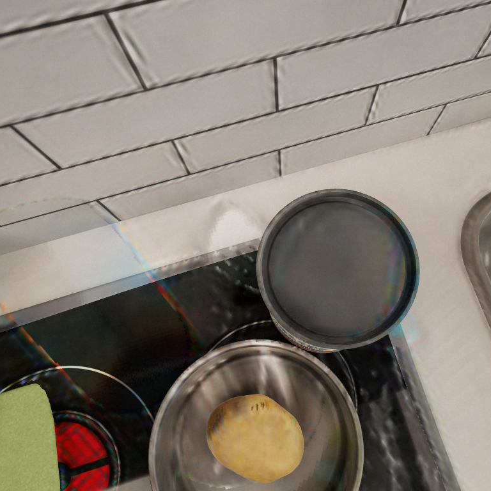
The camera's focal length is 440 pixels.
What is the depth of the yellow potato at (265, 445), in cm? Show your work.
True size ~ 4.7 cm
Edge pixels: (215, 407), (294, 468)
Size in pixels = sqrt((294 - 215)**2 + (468 - 407)**2) = 100 px
Distance = focal length * true size / size in pixels = 440 * 4.7 / 100 = 20.7 cm
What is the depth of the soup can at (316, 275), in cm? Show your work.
True size ~ 6.4 cm
Edge pixels: (260, 294), (414, 243)
Size in pixels = sqrt((414 - 260)**2 + (294 - 243)**2) = 162 px
Distance = focal length * true size / size in pixels = 440 * 6.4 / 162 = 17.4 cm
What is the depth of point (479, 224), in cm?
26.2
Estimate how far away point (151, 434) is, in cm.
20.2
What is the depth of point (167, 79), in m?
0.160
